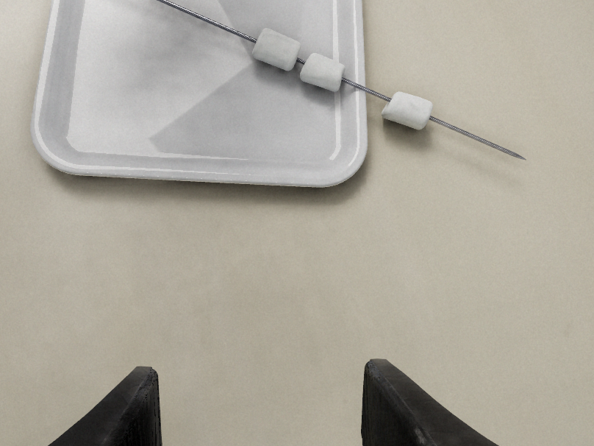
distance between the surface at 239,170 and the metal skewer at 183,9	11.0 cm
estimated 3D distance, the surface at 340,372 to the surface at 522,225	14.5 cm
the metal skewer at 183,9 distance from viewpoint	29.5 cm
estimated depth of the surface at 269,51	28.8 cm
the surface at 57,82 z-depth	27.6 cm
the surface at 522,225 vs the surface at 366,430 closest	The surface at 366,430
